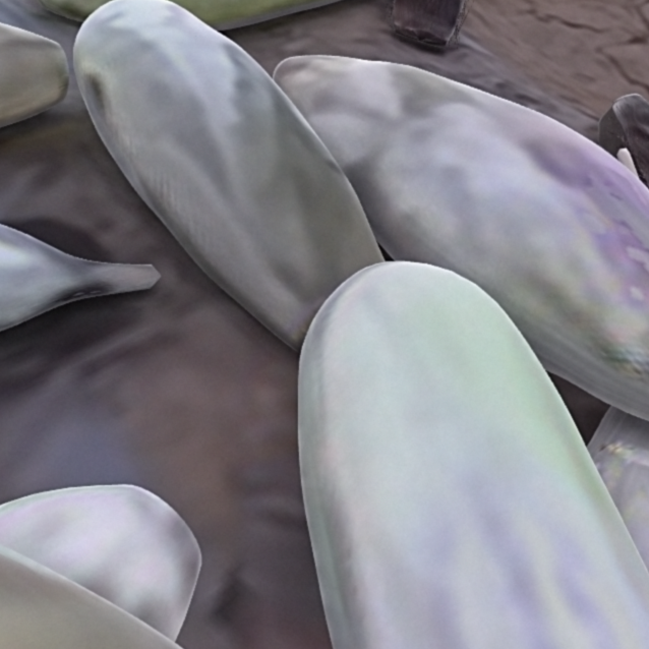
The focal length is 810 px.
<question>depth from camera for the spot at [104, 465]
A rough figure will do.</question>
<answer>0.20 m.</answer>
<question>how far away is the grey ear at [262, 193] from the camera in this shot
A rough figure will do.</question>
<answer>0.23 m.</answer>
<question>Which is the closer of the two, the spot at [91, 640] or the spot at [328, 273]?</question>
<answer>The spot at [91, 640].</answer>
